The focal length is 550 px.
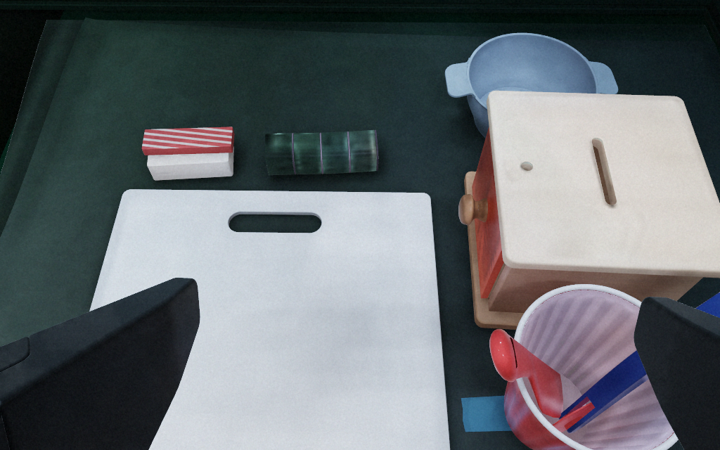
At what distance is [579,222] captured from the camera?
1.183 ft

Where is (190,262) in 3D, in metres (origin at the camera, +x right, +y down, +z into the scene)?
(-0.142, 0.032, 0.462)

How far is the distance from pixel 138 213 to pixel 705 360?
473 mm

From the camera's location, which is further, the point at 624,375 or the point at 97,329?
the point at 624,375

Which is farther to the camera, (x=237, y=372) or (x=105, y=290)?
(x=105, y=290)

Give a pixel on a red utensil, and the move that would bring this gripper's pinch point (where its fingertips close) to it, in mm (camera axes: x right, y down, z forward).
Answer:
(547,397), offset (102, 87, 223)

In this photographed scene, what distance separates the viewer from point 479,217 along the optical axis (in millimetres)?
428

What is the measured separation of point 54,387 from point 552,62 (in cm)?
56.0

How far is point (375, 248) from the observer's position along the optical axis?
1.543 ft

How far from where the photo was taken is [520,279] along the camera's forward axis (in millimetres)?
385

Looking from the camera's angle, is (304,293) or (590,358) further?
(304,293)

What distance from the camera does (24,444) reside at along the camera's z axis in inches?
2.46

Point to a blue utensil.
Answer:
(602,399)

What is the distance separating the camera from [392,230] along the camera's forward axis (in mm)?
480

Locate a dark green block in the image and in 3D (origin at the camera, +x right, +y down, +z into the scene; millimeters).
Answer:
(346,146), at (-12, -70, 495)

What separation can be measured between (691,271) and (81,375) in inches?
14.39

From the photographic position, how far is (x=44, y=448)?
66mm

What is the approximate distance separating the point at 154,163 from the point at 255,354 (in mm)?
201

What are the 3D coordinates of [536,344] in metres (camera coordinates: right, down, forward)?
(0.124, 0.084, 0.385)

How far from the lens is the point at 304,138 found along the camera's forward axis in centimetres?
50.0
